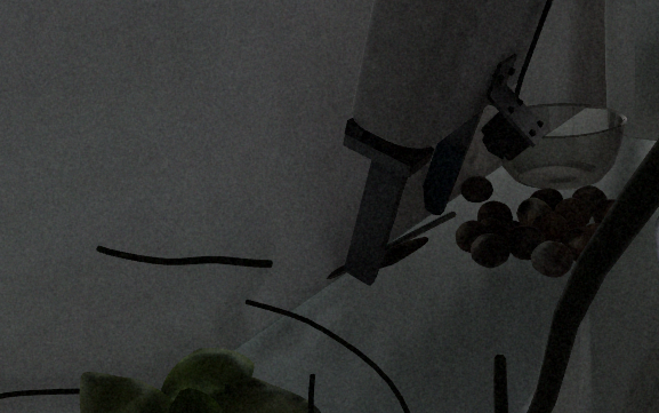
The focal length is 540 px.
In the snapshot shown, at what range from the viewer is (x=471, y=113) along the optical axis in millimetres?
273

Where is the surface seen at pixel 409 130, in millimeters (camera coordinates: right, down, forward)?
(35, -33, 234)

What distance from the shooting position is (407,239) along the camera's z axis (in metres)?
0.360

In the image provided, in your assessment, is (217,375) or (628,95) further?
(628,95)

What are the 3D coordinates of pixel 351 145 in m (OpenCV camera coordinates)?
(0.011, -0.029, 0.258)

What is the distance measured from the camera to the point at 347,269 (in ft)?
1.054

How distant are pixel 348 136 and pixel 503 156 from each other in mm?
93

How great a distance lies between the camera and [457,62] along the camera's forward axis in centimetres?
21.8

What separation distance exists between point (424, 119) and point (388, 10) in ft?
0.153

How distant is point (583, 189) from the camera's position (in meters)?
0.353

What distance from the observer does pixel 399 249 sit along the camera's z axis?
13.22 inches

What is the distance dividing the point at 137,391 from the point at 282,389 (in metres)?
0.063

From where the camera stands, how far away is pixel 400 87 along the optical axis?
0.226m

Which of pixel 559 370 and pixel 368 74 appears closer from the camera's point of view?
pixel 559 370

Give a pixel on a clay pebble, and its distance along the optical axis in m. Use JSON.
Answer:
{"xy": [555, 264], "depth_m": 0.284}

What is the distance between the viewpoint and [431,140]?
0.240 meters

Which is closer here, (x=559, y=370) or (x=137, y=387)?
(x=559, y=370)

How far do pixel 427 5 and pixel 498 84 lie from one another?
0.294 ft
